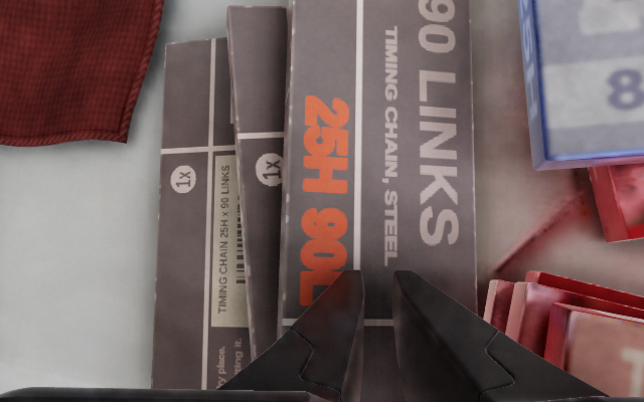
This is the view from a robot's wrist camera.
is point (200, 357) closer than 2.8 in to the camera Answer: no
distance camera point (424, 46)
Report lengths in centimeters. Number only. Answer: 12.5
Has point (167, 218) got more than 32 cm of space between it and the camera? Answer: no
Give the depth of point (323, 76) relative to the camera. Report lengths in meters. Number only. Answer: 0.119
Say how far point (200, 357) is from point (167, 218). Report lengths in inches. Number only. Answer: 1.7
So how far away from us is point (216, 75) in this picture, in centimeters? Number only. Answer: 15.1
